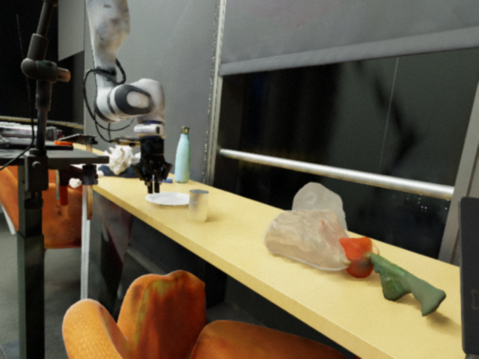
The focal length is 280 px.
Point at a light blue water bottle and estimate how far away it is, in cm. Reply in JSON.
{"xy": [183, 165], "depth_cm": 130.1}
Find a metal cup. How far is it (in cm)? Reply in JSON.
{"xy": [197, 200], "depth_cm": 77.7}
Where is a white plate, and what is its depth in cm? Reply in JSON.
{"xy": [174, 197], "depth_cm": 103.5}
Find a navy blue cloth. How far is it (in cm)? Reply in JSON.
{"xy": [105, 168], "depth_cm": 128.4}
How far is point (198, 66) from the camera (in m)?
1.441
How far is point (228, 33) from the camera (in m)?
1.264
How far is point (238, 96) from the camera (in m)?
1.411
